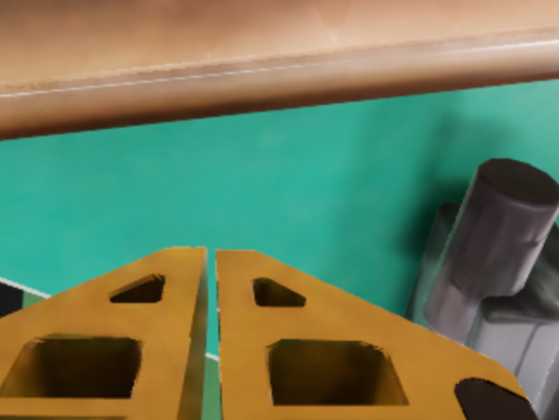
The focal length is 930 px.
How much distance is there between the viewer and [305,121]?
257 millimetres

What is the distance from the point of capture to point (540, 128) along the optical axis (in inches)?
10.79

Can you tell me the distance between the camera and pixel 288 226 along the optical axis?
10.95 inches

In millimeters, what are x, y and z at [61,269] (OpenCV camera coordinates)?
(-65, 18, 271)

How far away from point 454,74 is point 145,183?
0.352 ft

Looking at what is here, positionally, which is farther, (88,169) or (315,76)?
(88,169)

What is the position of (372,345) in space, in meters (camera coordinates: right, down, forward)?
(0.008, 0.012, 0.085)

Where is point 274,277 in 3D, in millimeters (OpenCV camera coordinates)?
(-1, 7, 96)

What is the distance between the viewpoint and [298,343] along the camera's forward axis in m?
0.09

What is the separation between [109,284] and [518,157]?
8.12 inches

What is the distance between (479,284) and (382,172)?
0.05 m

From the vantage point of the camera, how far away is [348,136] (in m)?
0.26

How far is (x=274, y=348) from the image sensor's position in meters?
0.09

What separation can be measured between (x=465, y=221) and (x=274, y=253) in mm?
65

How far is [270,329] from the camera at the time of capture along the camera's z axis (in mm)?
87

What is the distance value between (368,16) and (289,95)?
0.079 feet

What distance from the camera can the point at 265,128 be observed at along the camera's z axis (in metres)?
0.26

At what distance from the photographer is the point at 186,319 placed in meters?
0.09
